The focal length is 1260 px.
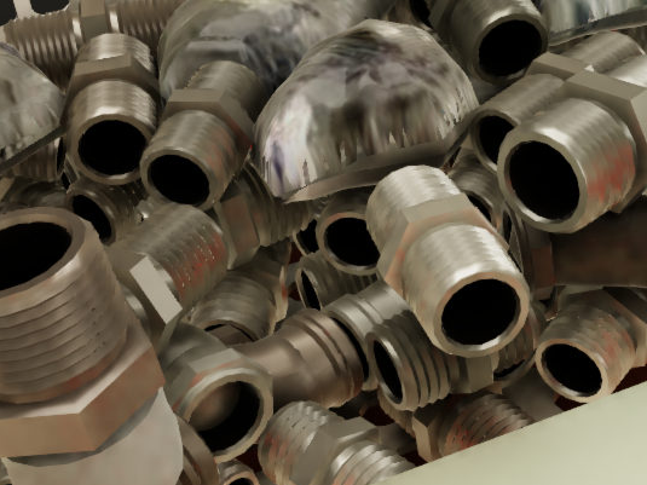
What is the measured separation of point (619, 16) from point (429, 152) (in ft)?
0.241

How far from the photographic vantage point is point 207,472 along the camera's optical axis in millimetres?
217

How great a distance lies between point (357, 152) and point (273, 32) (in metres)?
0.048

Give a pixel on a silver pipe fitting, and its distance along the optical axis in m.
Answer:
[454, 270], 0.213 m

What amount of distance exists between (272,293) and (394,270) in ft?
0.237

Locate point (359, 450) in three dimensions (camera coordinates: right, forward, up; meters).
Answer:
(0.007, 0.241, -0.040)

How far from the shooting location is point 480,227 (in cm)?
22.8

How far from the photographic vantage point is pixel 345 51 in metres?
0.268

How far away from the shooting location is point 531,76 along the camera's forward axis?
0.269 meters

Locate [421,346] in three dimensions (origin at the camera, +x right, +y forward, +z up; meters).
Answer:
(0.018, 0.235, -0.019)

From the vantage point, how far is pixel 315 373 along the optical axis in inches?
10.36

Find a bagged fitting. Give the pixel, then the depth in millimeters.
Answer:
[377,70], 262 millimeters

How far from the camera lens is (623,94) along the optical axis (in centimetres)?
23.7

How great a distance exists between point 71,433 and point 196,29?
14.2cm

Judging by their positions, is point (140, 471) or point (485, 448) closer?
point (485, 448)

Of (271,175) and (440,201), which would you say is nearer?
(440,201)

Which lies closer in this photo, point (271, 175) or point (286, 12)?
point (271, 175)

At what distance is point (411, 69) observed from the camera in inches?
10.28

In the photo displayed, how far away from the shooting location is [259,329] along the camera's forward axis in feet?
0.928
